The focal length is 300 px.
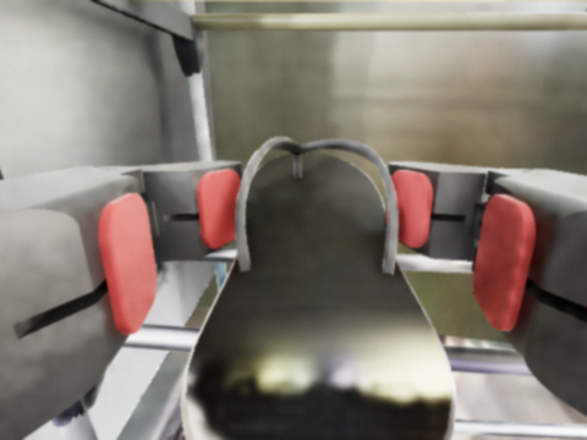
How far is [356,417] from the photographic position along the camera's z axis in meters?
0.071

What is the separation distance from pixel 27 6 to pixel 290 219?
0.179 m

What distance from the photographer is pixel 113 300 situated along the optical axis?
7.0cm

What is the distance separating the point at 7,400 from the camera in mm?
54

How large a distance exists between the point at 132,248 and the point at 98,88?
0.196 meters

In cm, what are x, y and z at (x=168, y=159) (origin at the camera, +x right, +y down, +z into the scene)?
(-13.0, -6.3, 31.8)

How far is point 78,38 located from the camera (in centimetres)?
19.8

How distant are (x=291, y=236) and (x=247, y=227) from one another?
0.083 feet

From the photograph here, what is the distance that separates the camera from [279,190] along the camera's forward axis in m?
0.208

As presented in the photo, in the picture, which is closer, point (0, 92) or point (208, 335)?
point (208, 335)

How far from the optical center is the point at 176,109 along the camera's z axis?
1.073 ft

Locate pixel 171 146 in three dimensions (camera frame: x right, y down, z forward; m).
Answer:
(-0.128, -0.078, 0.323)

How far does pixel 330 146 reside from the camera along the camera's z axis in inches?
7.13

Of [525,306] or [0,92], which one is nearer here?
[525,306]

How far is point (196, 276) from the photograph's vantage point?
414mm

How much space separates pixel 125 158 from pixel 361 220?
7.95 inches

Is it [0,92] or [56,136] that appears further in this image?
[56,136]
